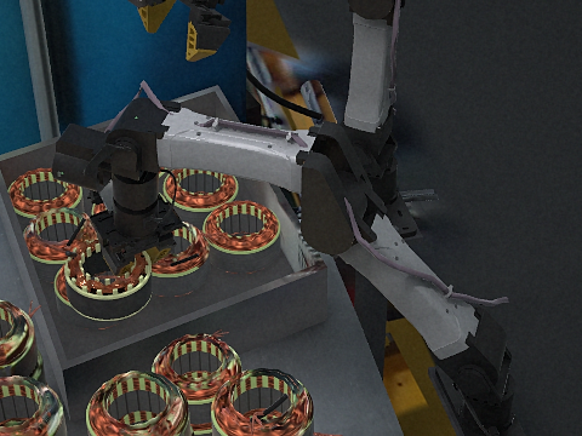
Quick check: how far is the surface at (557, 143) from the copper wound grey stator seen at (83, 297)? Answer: 1.90m
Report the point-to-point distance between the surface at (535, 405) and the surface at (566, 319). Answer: 0.26m
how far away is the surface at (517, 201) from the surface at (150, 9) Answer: 1.47m
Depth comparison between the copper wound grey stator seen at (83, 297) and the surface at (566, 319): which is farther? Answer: the surface at (566, 319)
